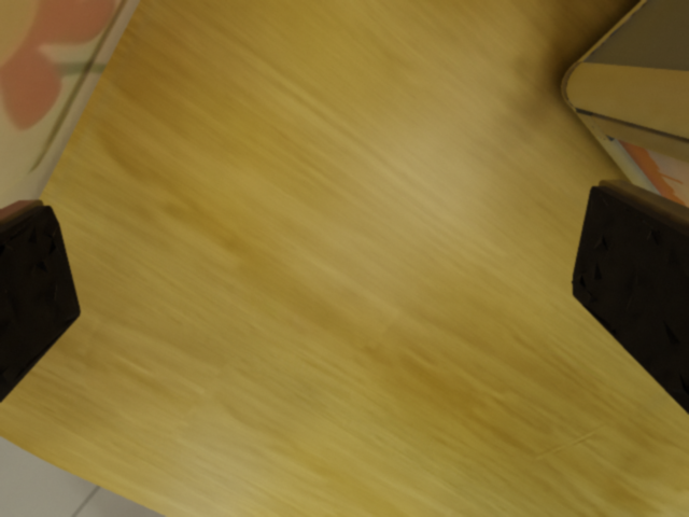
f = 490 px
Describe the move, relative to the hand, that would put the fingertips at the surface at <496, 294>.
108 mm right, 113 mm down, 194 mm forward
Before grasping the surface at <416, 140>, should you move the gripper right?
yes
How far is the surface at <416, 140> beyond where the jaws currently end, along the gripper axis?
194 mm
Does the surface at <176, 113> appear on the left or right relative to the tool tip?
left
Quick one: depth of the surface at <176, 113>?
268 mm
